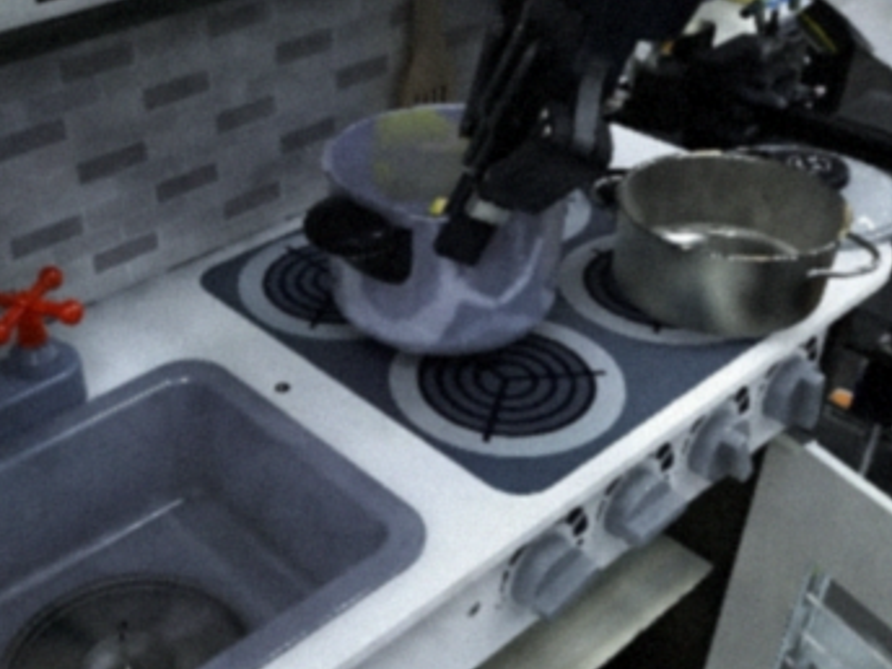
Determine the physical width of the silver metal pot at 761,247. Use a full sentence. The silver metal pot at 761,247 measures 12.6 centimeters across.
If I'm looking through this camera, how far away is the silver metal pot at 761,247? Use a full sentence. Seen from the camera, the silver metal pot at 761,247 lies at a depth of 66.0 centimeters.
